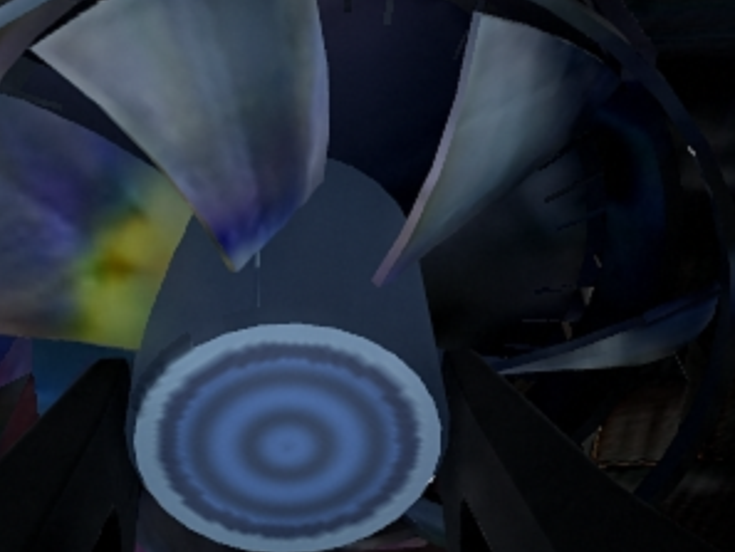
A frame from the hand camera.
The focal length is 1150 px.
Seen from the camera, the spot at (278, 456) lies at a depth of 11.0cm.
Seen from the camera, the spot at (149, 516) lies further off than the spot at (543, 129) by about 3.4cm.
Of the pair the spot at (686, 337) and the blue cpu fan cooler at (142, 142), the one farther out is the spot at (686, 337).
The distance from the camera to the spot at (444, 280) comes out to 14.0cm.
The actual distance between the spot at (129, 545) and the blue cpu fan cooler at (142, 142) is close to 4.0cm.
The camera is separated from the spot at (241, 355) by 10.3cm.
